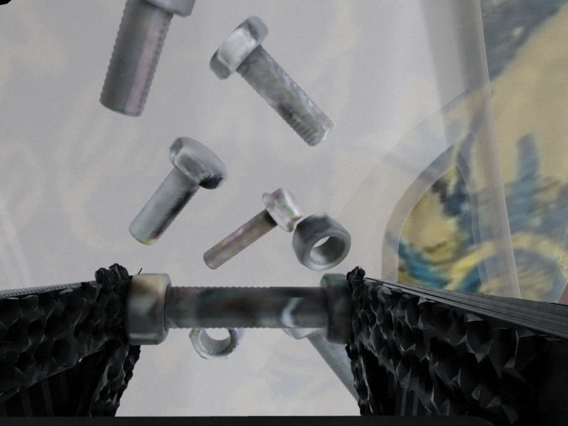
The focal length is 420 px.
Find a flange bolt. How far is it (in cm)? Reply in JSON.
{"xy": [280, 210], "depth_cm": 12.0}
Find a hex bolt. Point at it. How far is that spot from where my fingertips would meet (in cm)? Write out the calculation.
Where the fingertips would meet: at (244, 301), depth ≈ 10.3 cm
Hex bolt: at (289, 104), depth ≈ 11.6 cm
Forward = object depth - fingertip depth = 11.6 - 10.3 = 1.3 cm
Right of the fingertips ≈ 1.1 cm
Down from the fingertips ≈ -5.2 cm
Distance = √(forward² + right² + down²) = √(1.3² + 1.1² + (-5.2)²) = 5.5 cm
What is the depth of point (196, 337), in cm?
13.2
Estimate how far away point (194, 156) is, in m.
0.11
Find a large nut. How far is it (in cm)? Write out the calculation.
Position in the image: (313, 223)
Opposite edges: (297, 259), (343, 224)
Apparent size = √((343 - 297)² + (259 - 224)²) = 58 px
Real size ≈ 1.7 cm
Distance = focal length × real size / apparent size = 420 × 1.7 / 58 = 12.3 cm
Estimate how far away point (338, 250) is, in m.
0.13
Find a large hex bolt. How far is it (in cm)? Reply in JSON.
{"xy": [120, 87], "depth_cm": 11.3}
